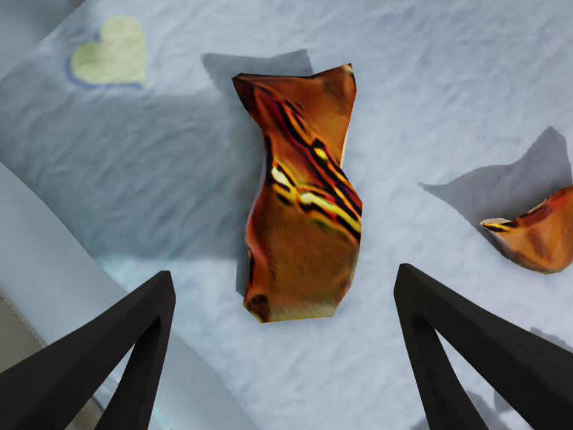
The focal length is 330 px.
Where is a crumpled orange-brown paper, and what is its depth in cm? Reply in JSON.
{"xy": [299, 192], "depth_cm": 13.0}
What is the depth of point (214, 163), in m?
0.166
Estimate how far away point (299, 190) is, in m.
0.130
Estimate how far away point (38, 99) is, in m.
0.170
